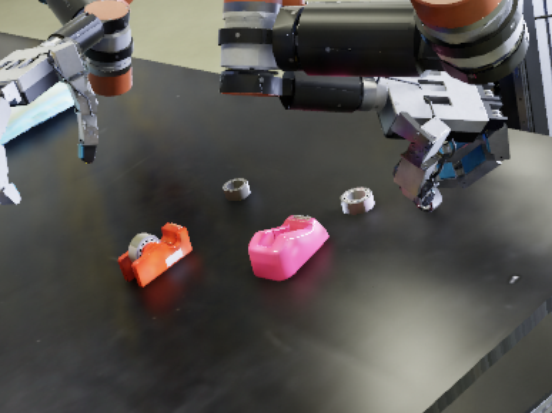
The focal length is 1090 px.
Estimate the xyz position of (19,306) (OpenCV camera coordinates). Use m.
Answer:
(-0.333, 0.130, 1.390)

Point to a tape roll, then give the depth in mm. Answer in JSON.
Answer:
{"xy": [351, 201], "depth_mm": 1387}

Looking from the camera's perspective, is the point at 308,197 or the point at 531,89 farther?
the point at 531,89

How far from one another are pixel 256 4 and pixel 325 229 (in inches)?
13.59

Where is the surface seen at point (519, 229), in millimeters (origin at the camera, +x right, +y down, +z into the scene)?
(281, 27, 1270)

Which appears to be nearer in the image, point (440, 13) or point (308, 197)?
point (440, 13)

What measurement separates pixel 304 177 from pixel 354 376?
45.6 cm

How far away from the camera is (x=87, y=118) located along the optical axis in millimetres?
1444

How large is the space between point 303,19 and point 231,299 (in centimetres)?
35.6

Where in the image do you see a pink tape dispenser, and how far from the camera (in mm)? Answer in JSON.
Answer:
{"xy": [264, 248], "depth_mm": 1288}

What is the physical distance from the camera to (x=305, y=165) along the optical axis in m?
1.54

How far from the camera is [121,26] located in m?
1.60

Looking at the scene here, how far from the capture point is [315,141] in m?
1.60

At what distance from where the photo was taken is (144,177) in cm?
163.4

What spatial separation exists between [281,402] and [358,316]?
15.0 cm

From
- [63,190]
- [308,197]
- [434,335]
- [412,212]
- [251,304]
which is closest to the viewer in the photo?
[434,335]

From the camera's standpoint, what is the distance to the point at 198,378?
3.831ft

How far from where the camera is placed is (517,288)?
1.17 metres

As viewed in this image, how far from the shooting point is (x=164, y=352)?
1225 mm
